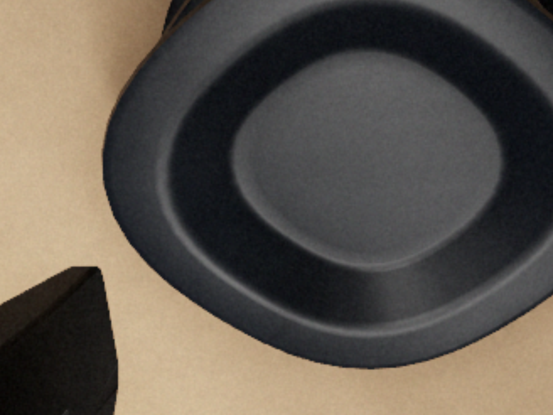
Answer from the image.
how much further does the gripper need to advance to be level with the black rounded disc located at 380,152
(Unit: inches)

About 1.5 in along the axis.

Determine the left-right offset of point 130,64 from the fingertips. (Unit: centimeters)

It's 3.6 cm left.

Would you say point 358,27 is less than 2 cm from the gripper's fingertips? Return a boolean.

False

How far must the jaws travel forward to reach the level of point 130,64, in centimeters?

About 5.4 cm along the axis.

